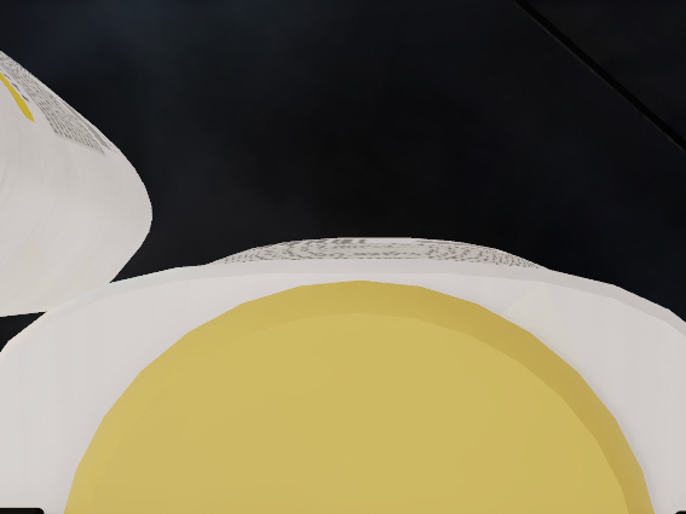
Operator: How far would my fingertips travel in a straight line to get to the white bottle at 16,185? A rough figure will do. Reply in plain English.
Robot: That's about 0.08 m.
